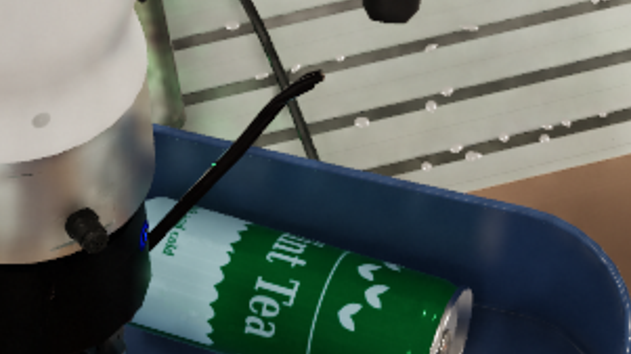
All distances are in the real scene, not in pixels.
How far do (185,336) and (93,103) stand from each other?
26.5 centimetres

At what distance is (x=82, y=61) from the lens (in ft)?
3.28

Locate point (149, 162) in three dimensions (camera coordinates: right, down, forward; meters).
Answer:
(-0.054, -0.005, 1.067)

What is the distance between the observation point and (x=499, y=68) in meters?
1.51

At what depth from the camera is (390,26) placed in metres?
1.52

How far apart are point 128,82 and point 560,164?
0.48m

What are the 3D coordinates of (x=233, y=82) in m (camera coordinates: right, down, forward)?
(-0.038, -0.044, 1.517)

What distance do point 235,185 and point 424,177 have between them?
22.8 cm

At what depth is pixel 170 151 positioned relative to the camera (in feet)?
4.15

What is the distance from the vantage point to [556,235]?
1227mm

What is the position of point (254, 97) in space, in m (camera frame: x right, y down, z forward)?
(-0.028, -0.037, 1.511)

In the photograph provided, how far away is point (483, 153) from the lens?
1489 millimetres

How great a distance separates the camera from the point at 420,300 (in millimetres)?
1239

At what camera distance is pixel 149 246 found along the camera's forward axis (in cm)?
113.6

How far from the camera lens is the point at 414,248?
1.27 metres
